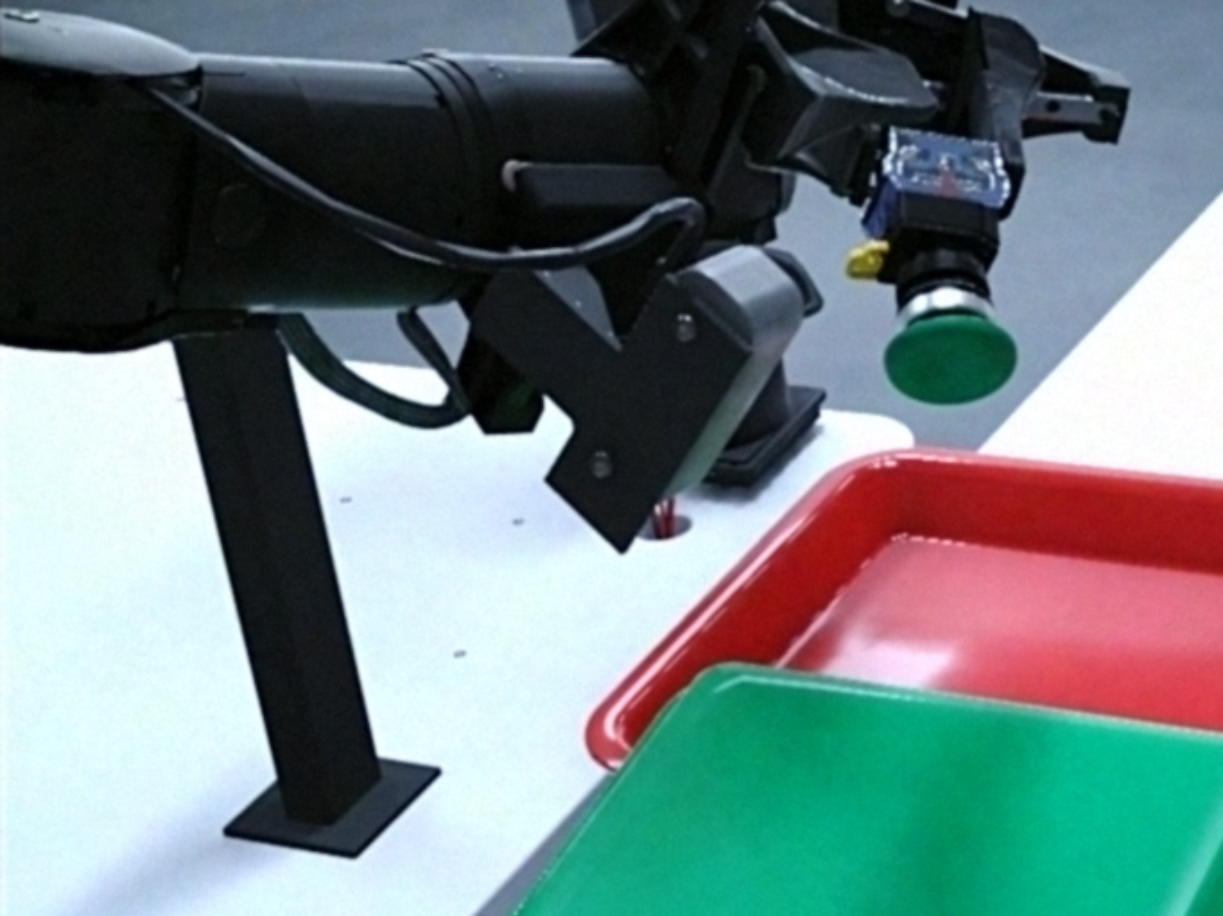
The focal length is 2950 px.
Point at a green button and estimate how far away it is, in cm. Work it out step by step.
Location: (917, 203)
Edges: (922, 132), (936, 404)
Apparent size = √((936 - 922)² + (404 - 132)²) = 272 px
Physical size ≈ 8.0 cm
Distance = focal length × physical size / apparent size = 2950 × 8.0 / 272 = 86.8 cm
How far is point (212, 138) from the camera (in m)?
0.603
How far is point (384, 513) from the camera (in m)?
1.309
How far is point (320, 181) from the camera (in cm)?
64.1
